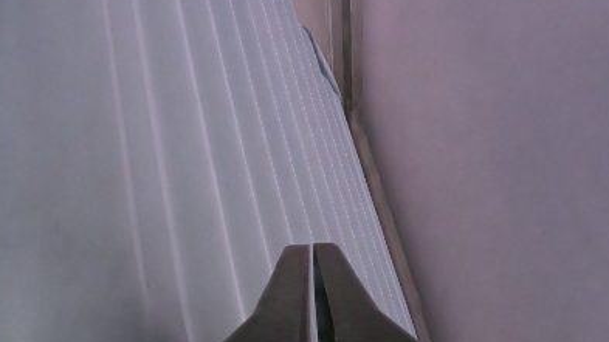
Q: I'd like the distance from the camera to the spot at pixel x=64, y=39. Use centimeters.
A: The spot at pixel x=64, y=39 sits 14.7 cm from the camera.
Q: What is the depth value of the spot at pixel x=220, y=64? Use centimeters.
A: The distance between the lens and the spot at pixel x=220, y=64 is 26.0 cm.
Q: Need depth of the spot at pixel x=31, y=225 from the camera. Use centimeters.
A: The distance between the camera and the spot at pixel x=31, y=225 comes out to 11.8 cm.
